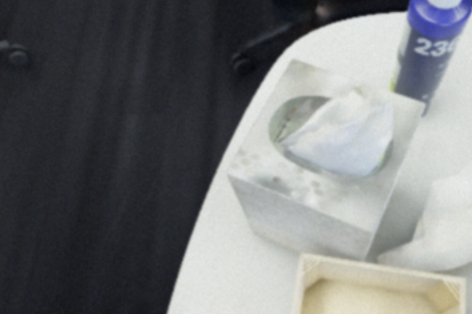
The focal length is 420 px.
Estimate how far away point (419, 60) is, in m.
0.369
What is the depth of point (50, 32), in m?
1.547
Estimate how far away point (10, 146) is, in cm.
135.7
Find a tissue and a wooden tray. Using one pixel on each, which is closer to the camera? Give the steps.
Tissue: at (341, 134), depth: about 21.8 cm
Wooden tray: at (387, 309), depth: about 37.4 cm
Depths: 21.8 < 37.4
Answer: tissue
